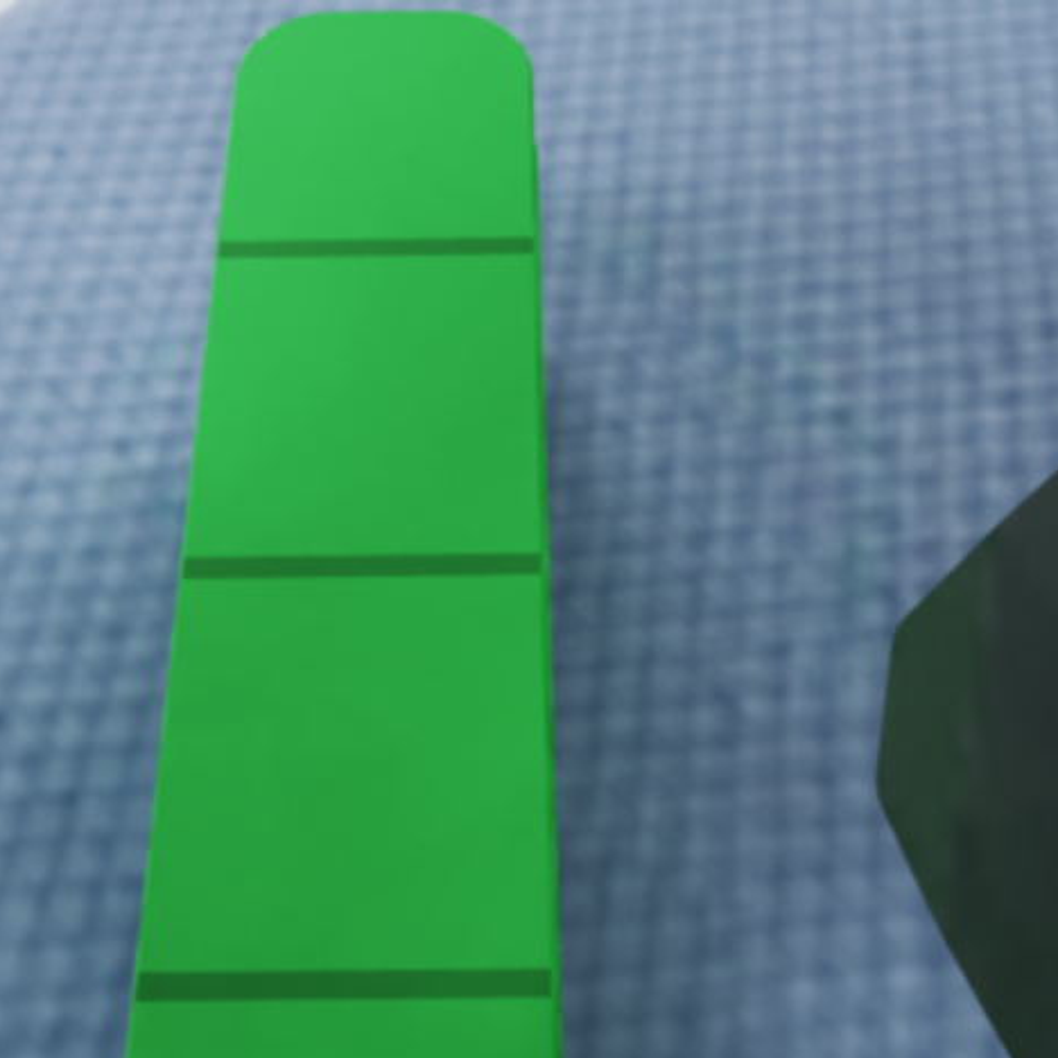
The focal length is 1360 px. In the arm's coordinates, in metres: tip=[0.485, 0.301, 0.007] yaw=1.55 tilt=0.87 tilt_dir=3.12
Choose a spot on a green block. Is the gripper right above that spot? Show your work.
Green block: at (376, 197)
Where the gripper would land: (319, 795)
Offset right in the image ≈ 0.002 m
Offset up in the image ≈ 0.057 m
Image right, in the arm's axes = (cos(yaw), sin(yaw)) = (cos(1.55), sin(1.55)) = (0.021, 1.000)
Image up, in the arm's axes = (-sin(yaw), cos(yaw)) = (-1.000, 0.021)
Move = offset right × image right + offset up × image up = 0.002 × (0.021, 1.000) + 0.057 × (-1.000, 0.021) = (-0.057, 0.003) m
New position = tip + move = (0.485, 0.301) + (-0.057, 0.003) = (0.428, 0.304) m
Length of the move = √((-0.057)² + 0.003²) = 0.057 m
Lined up (within 0.02 m)? 0.057 ≥ 0.02, so no
